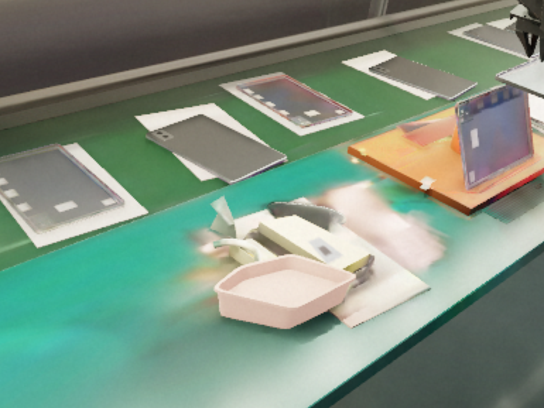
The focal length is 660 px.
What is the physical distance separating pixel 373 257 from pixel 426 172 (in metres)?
0.34

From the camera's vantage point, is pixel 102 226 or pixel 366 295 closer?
pixel 366 295

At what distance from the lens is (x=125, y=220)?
1115 mm

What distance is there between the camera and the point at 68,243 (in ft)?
3.42

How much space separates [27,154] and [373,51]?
1.15 meters

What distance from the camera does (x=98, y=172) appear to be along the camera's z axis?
123.3 cm

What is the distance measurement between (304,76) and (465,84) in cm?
44.5

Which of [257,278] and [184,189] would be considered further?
[184,189]

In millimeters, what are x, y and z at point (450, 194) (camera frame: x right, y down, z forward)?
(333, -17, 1250)

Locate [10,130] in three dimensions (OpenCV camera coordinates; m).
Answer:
(-0.537, -0.150, 1.340)

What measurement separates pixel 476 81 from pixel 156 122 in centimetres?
96.0

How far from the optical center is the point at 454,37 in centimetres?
222.6

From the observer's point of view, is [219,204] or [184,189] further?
[184,189]

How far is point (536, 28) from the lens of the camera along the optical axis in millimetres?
1238

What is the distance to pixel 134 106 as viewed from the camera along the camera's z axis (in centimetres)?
150.3

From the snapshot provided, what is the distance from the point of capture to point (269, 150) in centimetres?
137.3

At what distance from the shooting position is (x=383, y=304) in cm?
97.1
